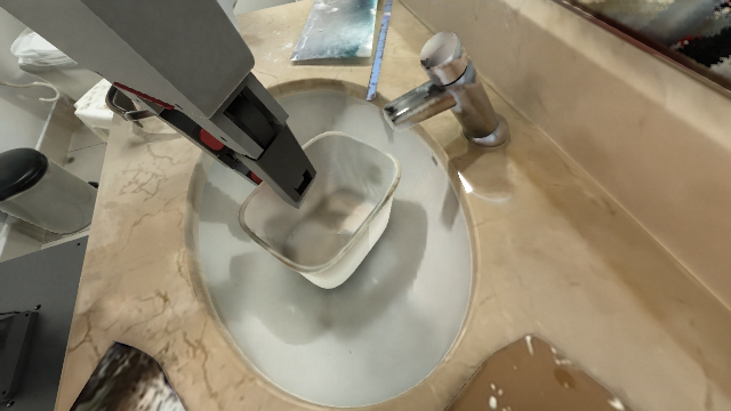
<question>Does the blue hacksaw blade seen at [377, 62] lie farther from the camera than the spot at pixel [195, 223]? Format: JSON</question>
<answer>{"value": true}</answer>
<question>the depth at the chrome tap seen at [419, 101] in mm? Format: JSON</question>
<answer>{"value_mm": 235}</answer>
<question>Work out how far the spot at pixel [688, 49] is from the camera's viewpoint. (in mm) Format: JSON</question>
<answer>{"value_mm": 194}</answer>
<question>Find the depth of the spot at pixel [640, 364]. (in mm) Format: JSON</question>
<answer>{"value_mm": 192}</answer>
<question>The spot at pixel [136, 308] vs the flat rectangular panel seen at [342, 37]: is the first one farther from the camera? Format: JSON</question>
<answer>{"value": false}</answer>
<question>I'm wondering how far the spot at pixel [640, 364] is from the chrome tap seen at [419, 101]. (in mm) Format: JSON</question>
<answer>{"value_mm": 261}</answer>
<question>Please give distance of the flat rectangular panel seen at [342, 37] from the blue hacksaw blade seen at [377, 62]. (in mm) Format: JSON</question>
<answer>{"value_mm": 82}</answer>
